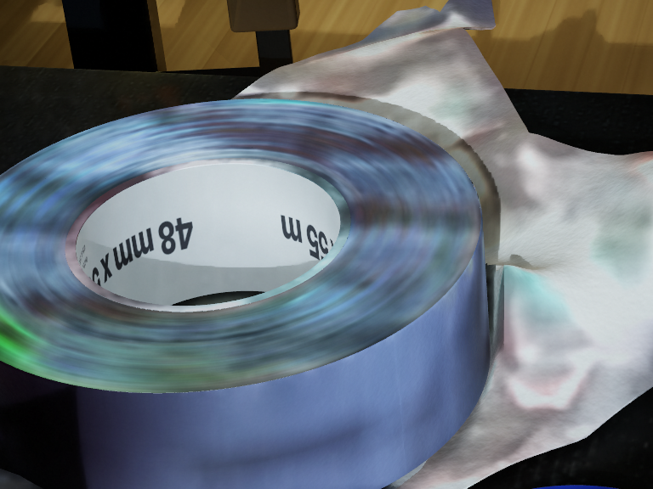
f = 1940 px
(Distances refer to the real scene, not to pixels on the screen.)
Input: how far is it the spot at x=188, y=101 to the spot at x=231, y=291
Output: 134 mm
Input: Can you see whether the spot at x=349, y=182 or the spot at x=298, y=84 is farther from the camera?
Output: the spot at x=298, y=84
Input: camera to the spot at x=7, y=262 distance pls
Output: 542 mm
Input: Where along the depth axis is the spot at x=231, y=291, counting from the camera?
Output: 606 mm
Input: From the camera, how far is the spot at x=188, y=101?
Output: 719 mm
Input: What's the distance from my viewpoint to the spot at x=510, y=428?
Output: 529 mm
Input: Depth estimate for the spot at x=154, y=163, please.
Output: 582 mm
